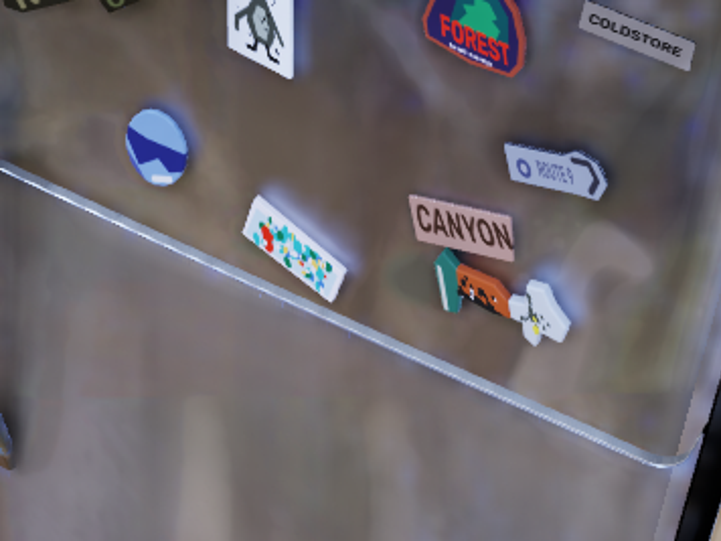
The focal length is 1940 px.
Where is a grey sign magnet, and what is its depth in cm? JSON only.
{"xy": [578, 163], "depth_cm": 136.0}
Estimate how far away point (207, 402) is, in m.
1.753
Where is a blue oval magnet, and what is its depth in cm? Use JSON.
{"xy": [165, 138], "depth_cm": 154.3}
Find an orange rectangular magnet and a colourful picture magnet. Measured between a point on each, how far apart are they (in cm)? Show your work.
Orange rectangular magnet: pixel (478, 238), depth ≈ 145.4 cm
Colourful picture magnet: pixel (272, 223), depth ≈ 154.6 cm
Gap across the image ≈ 16.7 cm
Depth gap = 154.6 − 145.4 = 9.2 cm
Total distance = √(gap across the image² + depth gap²) = √(16.7² + 9.2²) = 19.1 cm
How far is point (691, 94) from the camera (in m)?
1.284
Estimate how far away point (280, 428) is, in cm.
172.7
